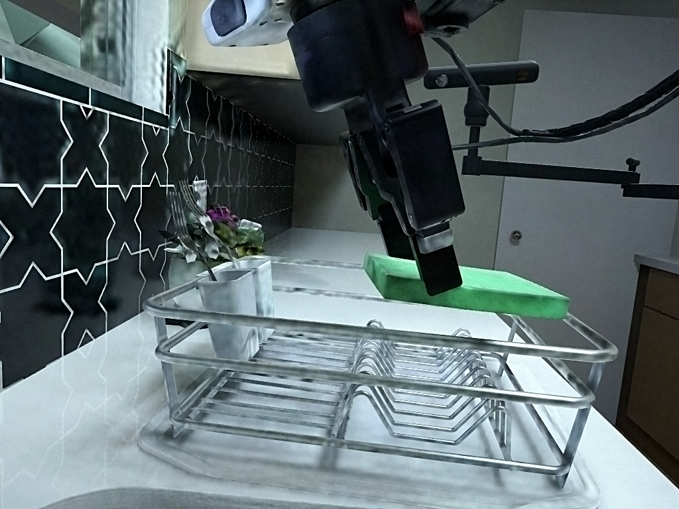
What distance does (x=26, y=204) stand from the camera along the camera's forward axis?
1.746 feet

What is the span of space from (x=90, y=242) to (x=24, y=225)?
0.14m

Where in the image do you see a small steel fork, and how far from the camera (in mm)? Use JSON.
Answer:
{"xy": [184, 238], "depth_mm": 535}

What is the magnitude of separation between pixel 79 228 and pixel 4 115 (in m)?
0.18

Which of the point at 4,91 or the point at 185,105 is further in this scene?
the point at 185,105

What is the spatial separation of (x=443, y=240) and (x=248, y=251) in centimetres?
51.3

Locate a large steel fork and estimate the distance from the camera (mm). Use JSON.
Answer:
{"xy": [209, 225], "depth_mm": 617}

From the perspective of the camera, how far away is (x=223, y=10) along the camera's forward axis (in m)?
0.30

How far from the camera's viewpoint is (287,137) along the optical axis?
2.23 m

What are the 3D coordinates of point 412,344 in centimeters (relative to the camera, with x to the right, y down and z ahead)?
(9.9, 12.3, 68.3)

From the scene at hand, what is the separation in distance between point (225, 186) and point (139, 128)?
20.36 inches

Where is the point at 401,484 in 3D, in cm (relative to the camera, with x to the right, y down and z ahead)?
(4.9, 18.4, 40.1)

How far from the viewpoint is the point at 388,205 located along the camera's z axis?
1.154 ft

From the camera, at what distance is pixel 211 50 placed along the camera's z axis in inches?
37.47

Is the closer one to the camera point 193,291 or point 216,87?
point 193,291

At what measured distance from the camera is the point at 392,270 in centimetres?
30.0

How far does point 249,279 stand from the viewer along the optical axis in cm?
55.1

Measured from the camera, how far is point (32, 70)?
0.52 m

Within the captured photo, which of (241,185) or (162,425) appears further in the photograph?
(241,185)

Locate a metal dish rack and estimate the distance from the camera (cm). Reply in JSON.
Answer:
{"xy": [408, 339], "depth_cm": 37.5}

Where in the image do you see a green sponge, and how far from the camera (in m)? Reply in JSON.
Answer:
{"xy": [402, 278], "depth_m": 0.285}
